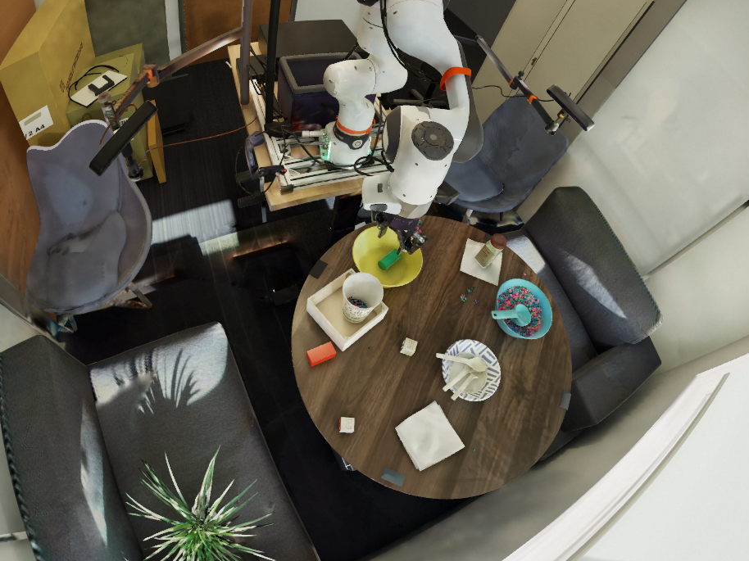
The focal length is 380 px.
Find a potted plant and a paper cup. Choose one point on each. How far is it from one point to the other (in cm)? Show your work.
Potted plant: pixel (202, 517), depth ≈ 97.6 cm
Paper cup: pixel (372, 297), depth ≈ 86.1 cm
Offset across the image ≈ 93.4 cm
Depth offset = 97.6 − 86.1 = 11.5 cm
Total distance = √(offset across the image² + depth offset²) = √(93.4² + 11.5²) = 94.1 cm
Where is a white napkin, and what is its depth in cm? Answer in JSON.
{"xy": [487, 273], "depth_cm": 106.5}
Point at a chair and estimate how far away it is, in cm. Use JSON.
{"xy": [74, 206], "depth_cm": 126.5}
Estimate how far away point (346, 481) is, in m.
1.667
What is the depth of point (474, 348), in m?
0.928
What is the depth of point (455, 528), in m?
1.439
